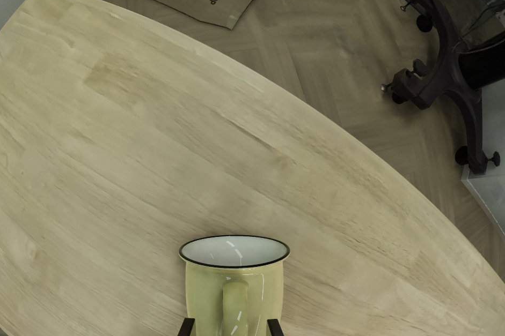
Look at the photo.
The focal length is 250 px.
What's the camera depth reading for the point at [100, 303]? Reply in plain English.
The camera depth at the point at [100, 303] is 24.0 centimetres.
Tell me the sideways offset of the point at [100, 303] relative to the end effector. Reply in plain English.
Seen from the wrist camera, the point at [100, 303] is offset from the fingertips by 15.2 centimetres to the left.
Should the hand be moved left or right to match up with the point at [166, 136]? Reply in plain English.
With respect to the fingers, the point at [166, 136] is located on the left.
Compute the distance along the gripper's forward axis from the finger tips to the point at [166, 136]. Reply in plain English.
In the gripper's forward direction, the gap from the tips to the point at [166, 136] measures 10.6 centimetres.
